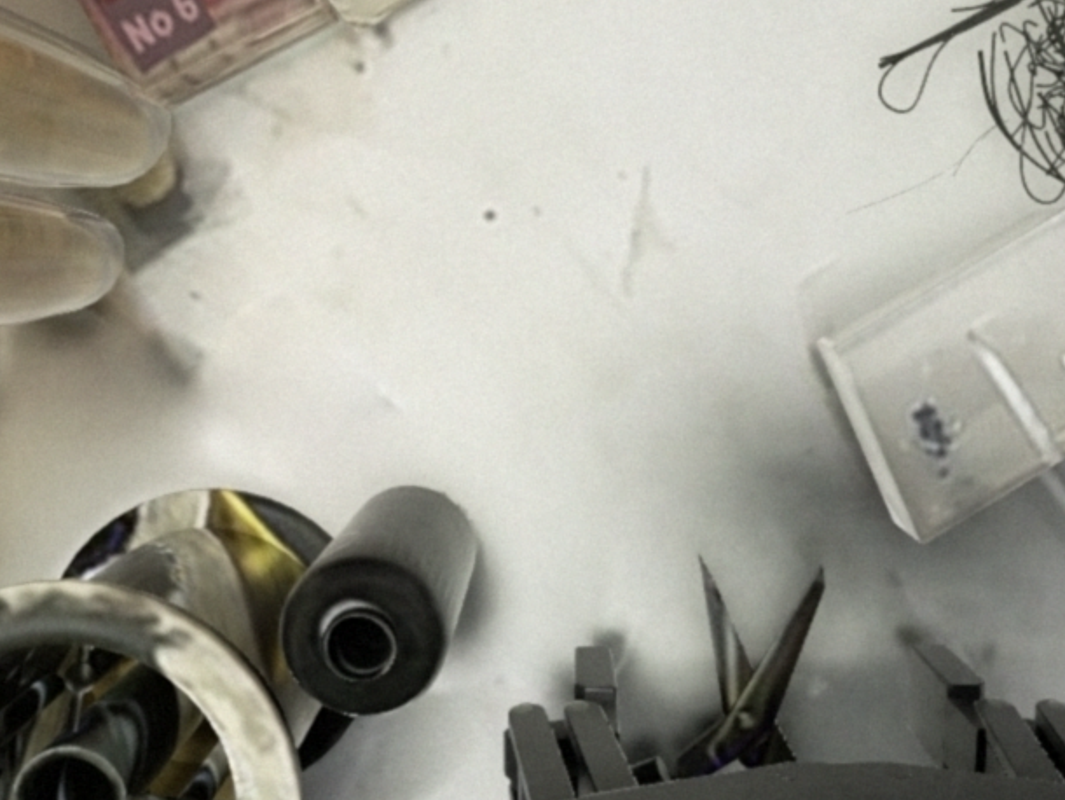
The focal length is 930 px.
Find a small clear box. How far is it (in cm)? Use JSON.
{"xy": [955, 399], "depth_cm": 19.4}
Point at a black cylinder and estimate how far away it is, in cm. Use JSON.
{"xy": [390, 633], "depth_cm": 15.7}
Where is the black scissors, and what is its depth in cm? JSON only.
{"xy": [723, 744], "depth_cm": 21.5}
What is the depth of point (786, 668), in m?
0.21
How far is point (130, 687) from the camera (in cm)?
17.4
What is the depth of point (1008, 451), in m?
0.20
